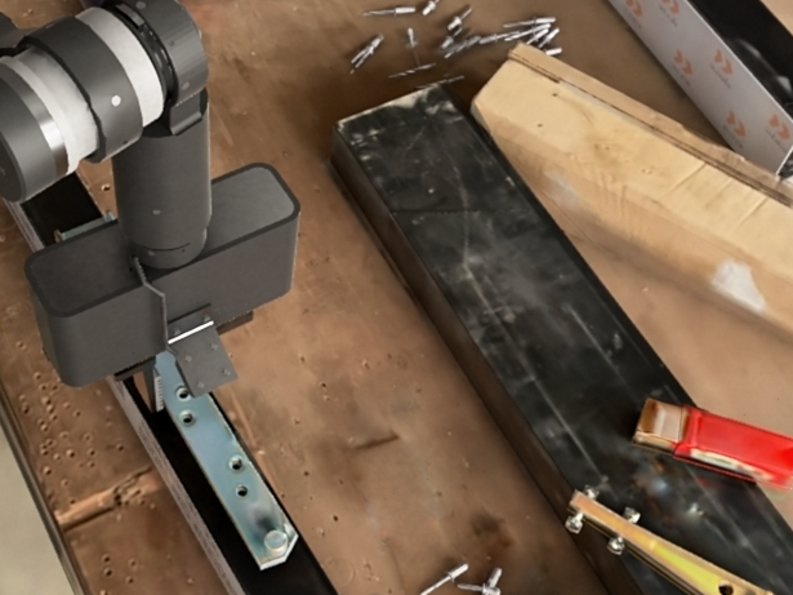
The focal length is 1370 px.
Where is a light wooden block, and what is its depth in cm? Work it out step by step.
Position in the image: (776, 261)
Opposite edges: (725, 309), (791, 182)
Size in the image = √((791 − 725)² + (309 − 182)²) = 143 px
Real size ≈ 10.5 cm
Depth = focal length × real size ÷ size in the image = 1370 × 10.5 ÷ 143 = 100.6 cm
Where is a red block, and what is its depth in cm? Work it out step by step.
Position in the image: (671, 436)
Opposite edges: (712, 468), (728, 417)
Size in the image = √((728 − 712)² + (468 − 417)²) = 53 px
Real size ≈ 3.3 cm
Depth = focal length × real size ÷ size in the image = 1370 × 3.3 ÷ 53 = 85.3 cm
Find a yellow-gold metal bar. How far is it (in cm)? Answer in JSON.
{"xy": [687, 573], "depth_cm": 79.9}
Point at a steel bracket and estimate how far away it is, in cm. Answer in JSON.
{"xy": [218, 448], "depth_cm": 81.5}
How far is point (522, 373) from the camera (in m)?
0.887
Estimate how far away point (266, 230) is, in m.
0.735
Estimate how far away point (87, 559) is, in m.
0.832
